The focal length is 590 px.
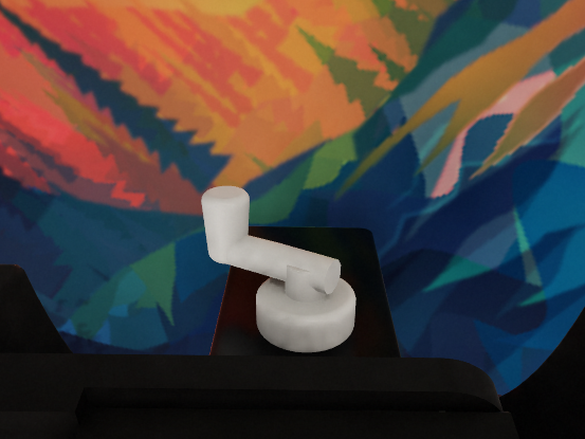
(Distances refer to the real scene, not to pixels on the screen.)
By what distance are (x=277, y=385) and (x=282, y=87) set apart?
0.536 feet

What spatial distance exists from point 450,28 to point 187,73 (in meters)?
0.084

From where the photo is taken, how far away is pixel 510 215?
0.209 meters

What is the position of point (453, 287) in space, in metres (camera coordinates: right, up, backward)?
(0.061, -0.026, -0.222)

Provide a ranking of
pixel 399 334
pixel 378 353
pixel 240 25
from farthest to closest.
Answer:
1. pixel 399 334
2. pixel 240 25
3. pixel 378 353

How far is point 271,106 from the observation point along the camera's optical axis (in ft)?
0.646

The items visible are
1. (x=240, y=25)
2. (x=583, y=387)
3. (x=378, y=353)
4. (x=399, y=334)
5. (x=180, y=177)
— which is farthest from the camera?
(x=399, y=334)

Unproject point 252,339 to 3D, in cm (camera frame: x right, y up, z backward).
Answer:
(-0.9, -2.8, -13.9)

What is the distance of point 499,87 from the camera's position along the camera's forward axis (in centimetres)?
19.0

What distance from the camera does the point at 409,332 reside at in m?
0.232

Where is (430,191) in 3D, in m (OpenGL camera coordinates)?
(0.048, 0.010, -0.207)

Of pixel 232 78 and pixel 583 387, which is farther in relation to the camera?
pixel 232 78

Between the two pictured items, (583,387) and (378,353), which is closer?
(583,387)

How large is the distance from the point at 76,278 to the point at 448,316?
0.144m

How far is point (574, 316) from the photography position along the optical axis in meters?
0.225

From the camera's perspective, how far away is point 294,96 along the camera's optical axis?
7.68 inches

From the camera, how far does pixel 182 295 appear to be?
0.230m

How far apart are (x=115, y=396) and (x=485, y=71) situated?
17.6 cm

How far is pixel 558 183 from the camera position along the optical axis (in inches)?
7.99

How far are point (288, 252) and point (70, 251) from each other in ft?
0.393

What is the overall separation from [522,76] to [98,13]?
135 millimetres

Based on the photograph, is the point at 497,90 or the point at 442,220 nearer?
the point at 497,90

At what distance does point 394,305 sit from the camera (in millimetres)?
227
